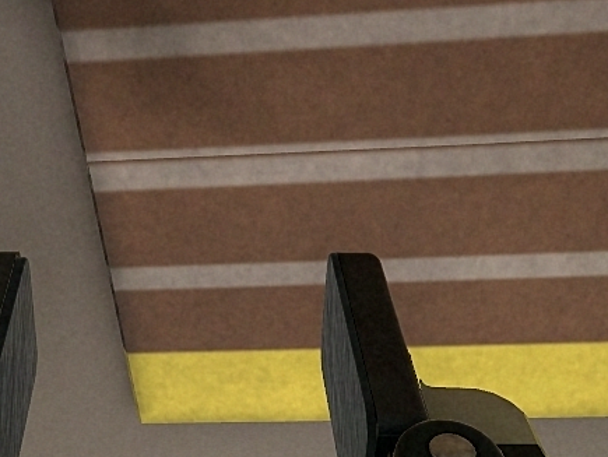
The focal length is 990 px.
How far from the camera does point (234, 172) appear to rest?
18.7cm

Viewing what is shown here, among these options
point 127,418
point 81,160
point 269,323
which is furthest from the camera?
point 127,418

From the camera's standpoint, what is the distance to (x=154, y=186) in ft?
0.618

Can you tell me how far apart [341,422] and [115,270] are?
0.263 feet

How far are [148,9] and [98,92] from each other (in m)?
0.020

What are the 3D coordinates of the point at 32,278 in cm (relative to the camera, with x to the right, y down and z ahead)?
(-5.9, 1.1, 21.0)

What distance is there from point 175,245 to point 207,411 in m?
0.050

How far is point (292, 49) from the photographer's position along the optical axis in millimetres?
170

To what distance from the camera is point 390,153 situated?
7.27 inches

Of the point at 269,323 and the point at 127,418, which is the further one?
the point at 127,418

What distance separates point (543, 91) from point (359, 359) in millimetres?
74

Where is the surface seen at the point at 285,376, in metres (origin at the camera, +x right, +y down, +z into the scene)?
(-0.004, 0.033, 0.222)

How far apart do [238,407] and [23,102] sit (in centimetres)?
8.8

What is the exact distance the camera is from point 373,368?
124 mm

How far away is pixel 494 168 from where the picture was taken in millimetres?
187

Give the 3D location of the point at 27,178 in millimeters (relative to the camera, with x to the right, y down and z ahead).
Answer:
(-55, -10, 193)

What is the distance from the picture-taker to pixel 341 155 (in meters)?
0.185

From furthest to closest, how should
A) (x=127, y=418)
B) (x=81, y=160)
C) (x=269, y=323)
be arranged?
1. (x=127, y=418)
2. (x=269, y=323)
3. (x=81, y=160)

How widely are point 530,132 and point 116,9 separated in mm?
77

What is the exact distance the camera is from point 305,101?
17.7 cm

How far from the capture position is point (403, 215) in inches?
7.64

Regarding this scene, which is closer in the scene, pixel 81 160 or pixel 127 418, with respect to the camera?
pixel 81 160
